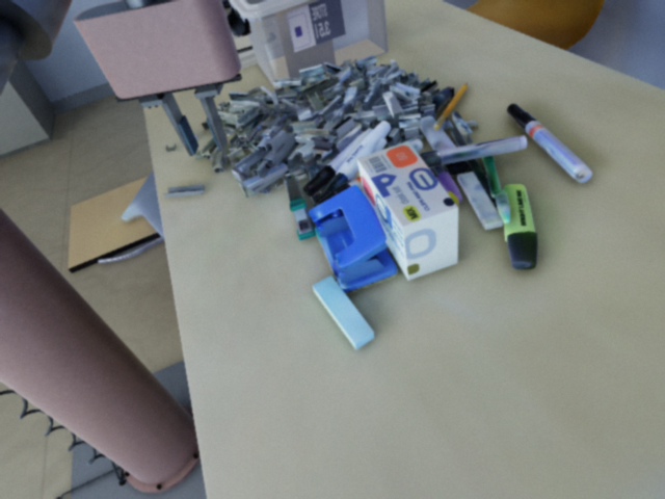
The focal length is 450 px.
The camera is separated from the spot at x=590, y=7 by 1.153 metres.
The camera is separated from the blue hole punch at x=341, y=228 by 0.446 metres.
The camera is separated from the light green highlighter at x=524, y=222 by 0.398 metres.
